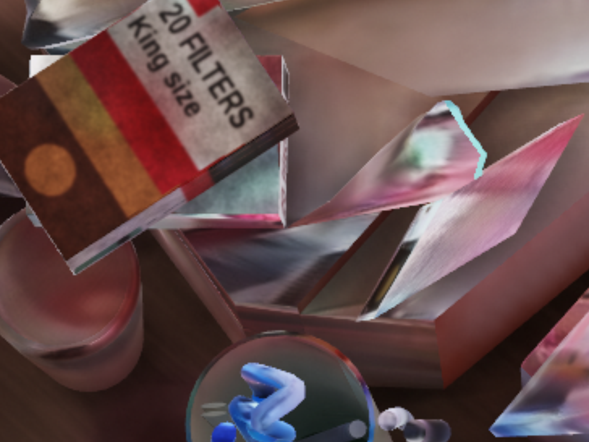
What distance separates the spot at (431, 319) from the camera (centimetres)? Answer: About 159 cm
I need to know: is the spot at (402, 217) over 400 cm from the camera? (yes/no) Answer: No
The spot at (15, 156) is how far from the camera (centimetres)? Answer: About 155 cm
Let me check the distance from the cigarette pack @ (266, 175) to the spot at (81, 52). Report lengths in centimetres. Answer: About 7 cm
